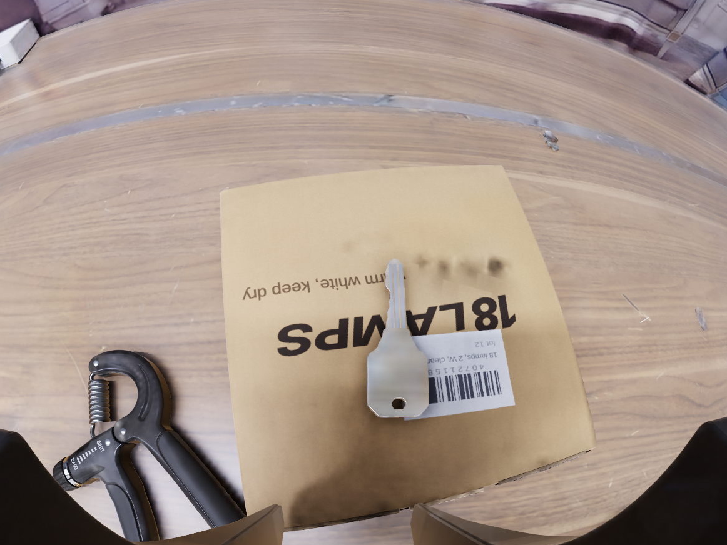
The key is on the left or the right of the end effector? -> right
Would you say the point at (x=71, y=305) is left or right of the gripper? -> left
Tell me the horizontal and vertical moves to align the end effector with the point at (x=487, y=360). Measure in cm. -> right 6.0 cm / up 3.0 cm
